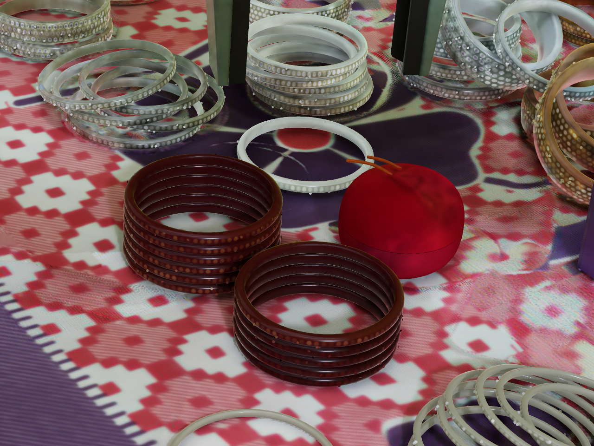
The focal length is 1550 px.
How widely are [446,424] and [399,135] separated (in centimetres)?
24.2

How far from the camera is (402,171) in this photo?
0.648 metres

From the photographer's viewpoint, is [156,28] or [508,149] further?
[156,28]

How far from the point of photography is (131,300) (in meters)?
0.631

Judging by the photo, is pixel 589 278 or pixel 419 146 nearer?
pixel 589 278

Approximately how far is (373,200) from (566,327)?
0.307ft

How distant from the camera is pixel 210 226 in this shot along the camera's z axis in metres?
0.677

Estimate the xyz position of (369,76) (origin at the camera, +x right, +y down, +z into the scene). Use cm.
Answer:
(3.7, -7.4, 78.3)

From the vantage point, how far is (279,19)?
2.606 ft

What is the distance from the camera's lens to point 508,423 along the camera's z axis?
579 millimetres

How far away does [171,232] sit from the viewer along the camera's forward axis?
0.617 metres

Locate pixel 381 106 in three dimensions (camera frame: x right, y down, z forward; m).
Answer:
(0.042, -0.059, 0.783)

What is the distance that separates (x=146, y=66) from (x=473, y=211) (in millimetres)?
184

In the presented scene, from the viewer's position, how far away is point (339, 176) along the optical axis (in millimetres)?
723

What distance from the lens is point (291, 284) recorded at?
63.3 centimetres

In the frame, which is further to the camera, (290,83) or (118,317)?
(290,83)

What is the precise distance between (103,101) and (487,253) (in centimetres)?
19.1

